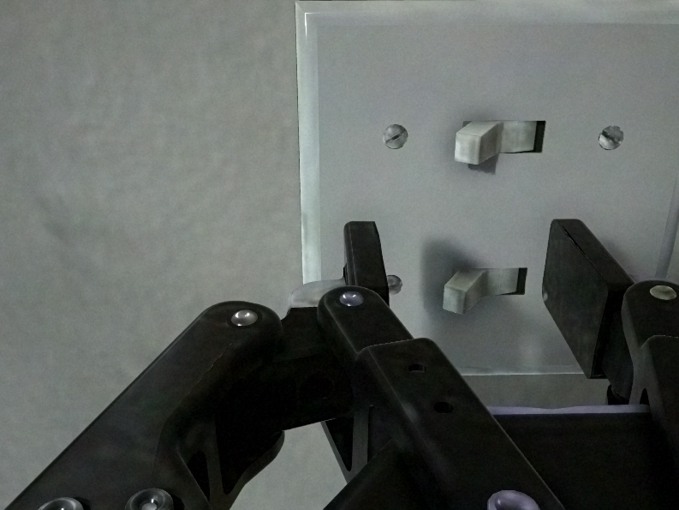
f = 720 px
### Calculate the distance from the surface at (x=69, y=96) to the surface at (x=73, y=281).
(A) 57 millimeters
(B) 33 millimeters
A

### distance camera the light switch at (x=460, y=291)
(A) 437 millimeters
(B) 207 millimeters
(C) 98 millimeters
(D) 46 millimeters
B

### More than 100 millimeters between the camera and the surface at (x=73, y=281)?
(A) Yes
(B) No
A

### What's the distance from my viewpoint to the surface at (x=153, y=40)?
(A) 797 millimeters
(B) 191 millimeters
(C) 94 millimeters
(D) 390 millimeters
B

